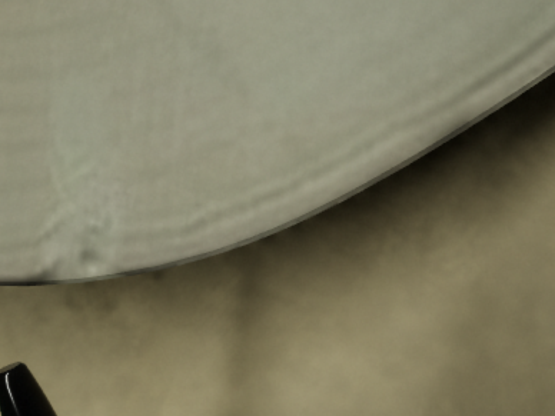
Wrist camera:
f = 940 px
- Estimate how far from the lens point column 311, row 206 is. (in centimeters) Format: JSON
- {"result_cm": 17.5}
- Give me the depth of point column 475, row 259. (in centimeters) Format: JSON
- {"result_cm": 21.2}
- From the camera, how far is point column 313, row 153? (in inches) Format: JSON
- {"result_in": 7.0}
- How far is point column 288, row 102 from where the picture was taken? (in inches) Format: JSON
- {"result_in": 7.2}
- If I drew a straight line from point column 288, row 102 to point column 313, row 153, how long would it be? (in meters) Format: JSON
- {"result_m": 0.012}
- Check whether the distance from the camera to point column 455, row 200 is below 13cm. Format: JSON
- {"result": false}
